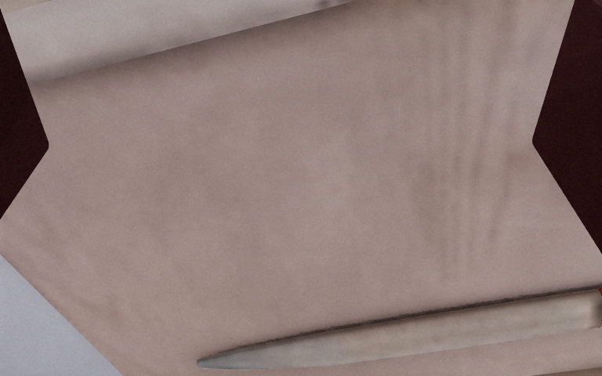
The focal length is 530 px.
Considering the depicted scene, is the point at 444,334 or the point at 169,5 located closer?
the point at 169,5

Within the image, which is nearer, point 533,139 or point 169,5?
point 533,139

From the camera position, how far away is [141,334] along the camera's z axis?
0.274m

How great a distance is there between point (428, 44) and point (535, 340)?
0.187 metres

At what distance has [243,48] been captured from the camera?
0.541 feet

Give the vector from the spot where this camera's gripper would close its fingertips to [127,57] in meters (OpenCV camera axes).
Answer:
(-0.048, -0.021, 0.075)

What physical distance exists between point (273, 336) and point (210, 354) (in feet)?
0.130

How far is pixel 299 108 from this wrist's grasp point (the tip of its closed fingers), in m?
0.105

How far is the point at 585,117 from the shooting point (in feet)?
0.216

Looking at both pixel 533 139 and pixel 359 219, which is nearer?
pixel 533 139

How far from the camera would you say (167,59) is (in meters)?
0.167

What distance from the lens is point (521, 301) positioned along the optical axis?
9.71 inches

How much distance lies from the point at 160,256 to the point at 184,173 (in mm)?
52

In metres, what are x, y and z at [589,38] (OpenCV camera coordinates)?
(0.036, -0.018, 0.065)

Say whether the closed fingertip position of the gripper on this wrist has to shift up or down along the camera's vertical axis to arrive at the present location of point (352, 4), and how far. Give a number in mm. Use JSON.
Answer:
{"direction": "up", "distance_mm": 38}

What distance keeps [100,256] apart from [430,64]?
0.528ft

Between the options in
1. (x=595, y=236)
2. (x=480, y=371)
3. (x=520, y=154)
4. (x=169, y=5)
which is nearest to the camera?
(x=595, y=236)

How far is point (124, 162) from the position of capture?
196 mm

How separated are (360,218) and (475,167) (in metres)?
0.050

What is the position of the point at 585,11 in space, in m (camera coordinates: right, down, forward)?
(0.036, -0.022, 0.066)

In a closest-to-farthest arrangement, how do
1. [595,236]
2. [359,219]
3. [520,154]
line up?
[595,236] → [520,154] → [359,219]

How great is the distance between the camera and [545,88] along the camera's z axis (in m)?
0.174

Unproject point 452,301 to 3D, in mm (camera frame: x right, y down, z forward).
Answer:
(73, 54, 253)

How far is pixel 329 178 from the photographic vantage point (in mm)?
201

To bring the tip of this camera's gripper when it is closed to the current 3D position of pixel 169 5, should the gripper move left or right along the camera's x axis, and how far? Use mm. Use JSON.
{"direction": "left", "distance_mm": 33}

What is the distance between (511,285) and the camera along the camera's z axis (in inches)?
9.61

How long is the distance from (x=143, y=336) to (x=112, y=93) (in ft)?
0.488
